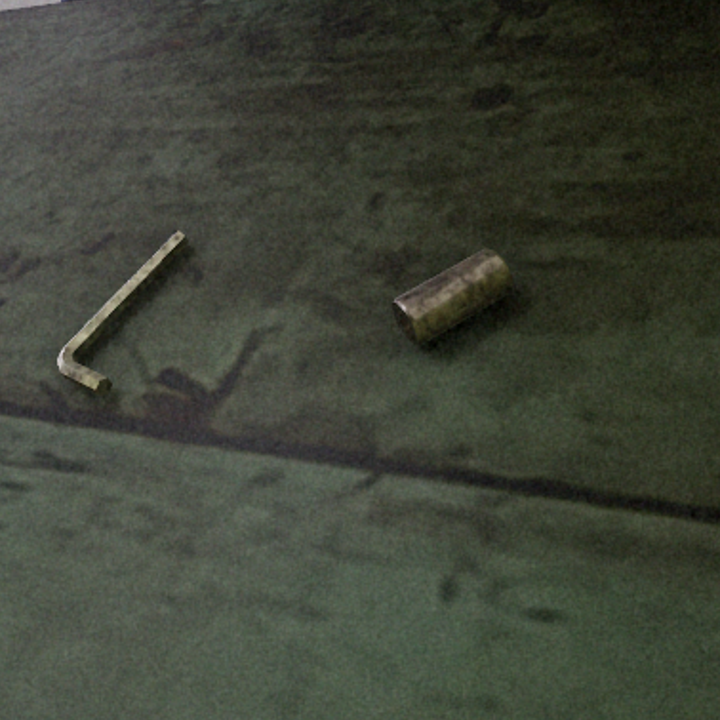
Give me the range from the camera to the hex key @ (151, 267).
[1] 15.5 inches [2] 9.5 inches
2
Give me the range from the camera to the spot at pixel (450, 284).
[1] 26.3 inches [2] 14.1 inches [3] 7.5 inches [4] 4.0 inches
3
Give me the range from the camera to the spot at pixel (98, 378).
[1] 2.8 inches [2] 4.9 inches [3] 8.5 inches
3
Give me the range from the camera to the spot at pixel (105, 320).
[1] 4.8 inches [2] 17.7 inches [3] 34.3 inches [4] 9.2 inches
4
